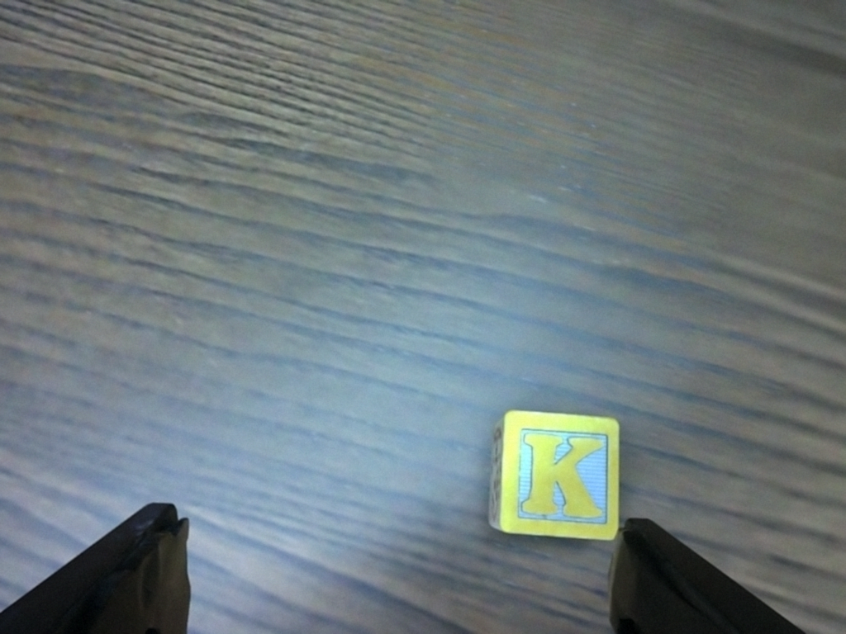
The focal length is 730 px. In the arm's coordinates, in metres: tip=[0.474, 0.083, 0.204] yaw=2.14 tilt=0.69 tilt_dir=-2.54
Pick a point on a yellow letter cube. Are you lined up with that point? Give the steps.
Yellow letter cube: pixel (536, 486)
Spot straight below the gripper: (409, 521)
Offset right in the image ~ 0.031 m
Offset up in the image ~ 0.010 m
Image right, in the arm's axes = (cos(yaw), sin(yaw)) = (cos(2.14), sin(2.14)) = (-0.539, 0.842)
Image up, in the arm's axes = (-sin(yaw), cos(yaw)) = (-0.842, -0.539)
Move = offset right * image right + offset up * image up = 0.031 * (-0.539, 0.842) + 0.010 * (-0.842, -0.539) = (-0.025, 0.021) m
New position = tip + move = (0.474, 0.083) + (-0.025, 0.021) = (0.449, 0.104) m
Length of the move = sqrt((-0.025)**2 + 0.021**2) = 0.033 m
Lined up (within 0.02 m)? 0.033 >= 0.02, so no
